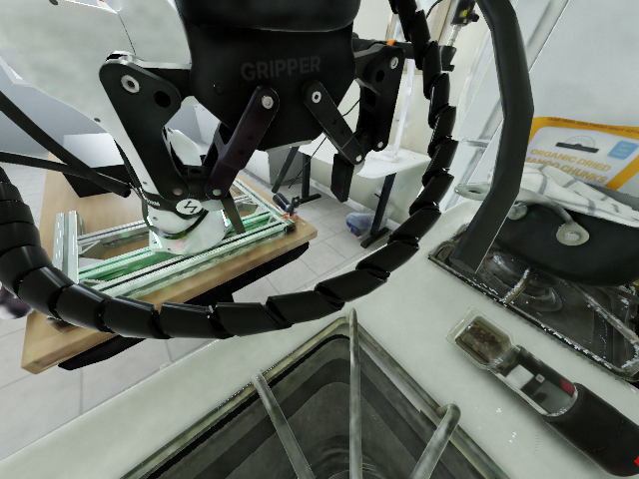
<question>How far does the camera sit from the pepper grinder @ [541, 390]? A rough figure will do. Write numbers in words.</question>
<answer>Sixteen centimetres</answer>
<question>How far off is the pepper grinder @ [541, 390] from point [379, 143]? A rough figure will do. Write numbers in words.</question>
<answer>Twenty-three centimetres</answer>
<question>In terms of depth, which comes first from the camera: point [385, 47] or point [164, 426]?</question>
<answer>Point [385, 47]</answer>
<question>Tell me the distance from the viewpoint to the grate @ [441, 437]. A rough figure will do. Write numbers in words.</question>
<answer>Thirteen centimetres</answer>
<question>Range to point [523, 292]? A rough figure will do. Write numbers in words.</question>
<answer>Thirty centimetres</answer>
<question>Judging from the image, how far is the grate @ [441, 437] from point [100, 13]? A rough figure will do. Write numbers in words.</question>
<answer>Fifty-six centimetres</answer>
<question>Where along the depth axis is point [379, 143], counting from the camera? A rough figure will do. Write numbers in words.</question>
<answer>Fifteen centimetres</answer>
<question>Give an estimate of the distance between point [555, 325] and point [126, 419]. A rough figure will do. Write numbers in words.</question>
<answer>Forty-six centimetres</answer>
